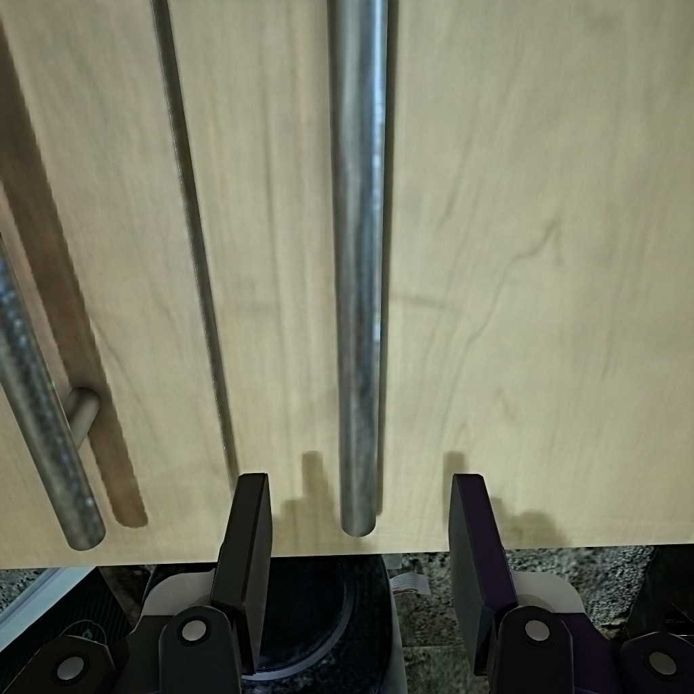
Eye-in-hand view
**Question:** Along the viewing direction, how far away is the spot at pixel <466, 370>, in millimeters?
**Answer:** 204 mm

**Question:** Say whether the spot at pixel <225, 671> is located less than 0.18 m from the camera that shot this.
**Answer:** yes

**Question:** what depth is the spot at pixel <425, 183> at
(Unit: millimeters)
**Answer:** 168 mm

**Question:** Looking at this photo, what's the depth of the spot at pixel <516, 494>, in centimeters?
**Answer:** 23.9 cm

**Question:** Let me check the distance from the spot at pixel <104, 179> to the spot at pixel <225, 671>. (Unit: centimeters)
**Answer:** 12.5 cm

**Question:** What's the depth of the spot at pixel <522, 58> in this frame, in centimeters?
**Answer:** 15.1 cm

